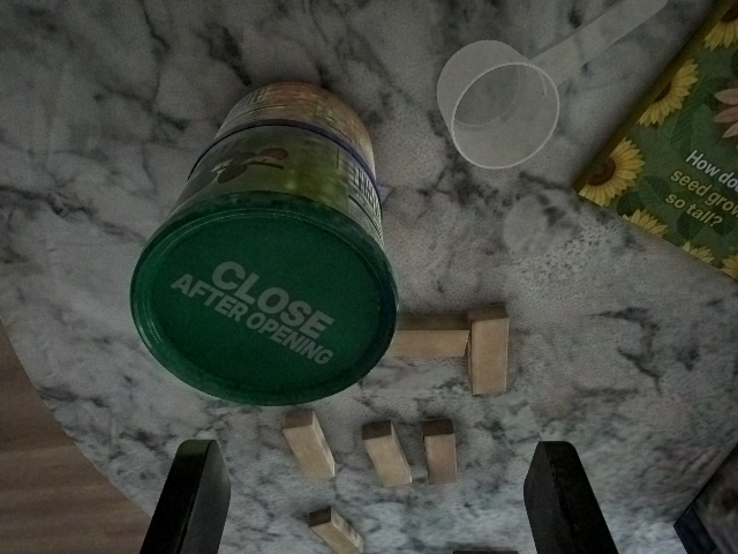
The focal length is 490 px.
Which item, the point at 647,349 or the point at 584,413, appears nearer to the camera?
the point at 647,349

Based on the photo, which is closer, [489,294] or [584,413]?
[489,294]

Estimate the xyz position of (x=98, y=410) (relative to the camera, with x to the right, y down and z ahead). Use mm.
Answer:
(-215, 106, 388)

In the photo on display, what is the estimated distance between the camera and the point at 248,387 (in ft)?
0.599

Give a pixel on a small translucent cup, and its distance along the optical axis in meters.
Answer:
(477,128), 0.259 meters

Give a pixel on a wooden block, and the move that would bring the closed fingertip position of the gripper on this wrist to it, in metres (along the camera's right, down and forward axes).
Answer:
(434,435), offset (0.051, 0.092, 0.284)

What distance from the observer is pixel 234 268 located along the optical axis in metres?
0.151

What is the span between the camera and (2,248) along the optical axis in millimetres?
295

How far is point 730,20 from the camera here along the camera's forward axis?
0.224m

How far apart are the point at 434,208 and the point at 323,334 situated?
14.5cm

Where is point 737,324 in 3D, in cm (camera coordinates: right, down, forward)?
(26.8, 3.5, 35.5)

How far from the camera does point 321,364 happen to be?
0.178m

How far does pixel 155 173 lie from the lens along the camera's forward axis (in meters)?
0.270

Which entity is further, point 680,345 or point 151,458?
point 151,458

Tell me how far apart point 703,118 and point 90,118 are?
1.033 ft

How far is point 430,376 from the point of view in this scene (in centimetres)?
37.7

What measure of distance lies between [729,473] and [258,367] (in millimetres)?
488

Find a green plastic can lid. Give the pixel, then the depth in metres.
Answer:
(230, 307), 0.160 metres

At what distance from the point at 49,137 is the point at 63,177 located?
2.2 centimetres

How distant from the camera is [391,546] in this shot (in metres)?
0.543
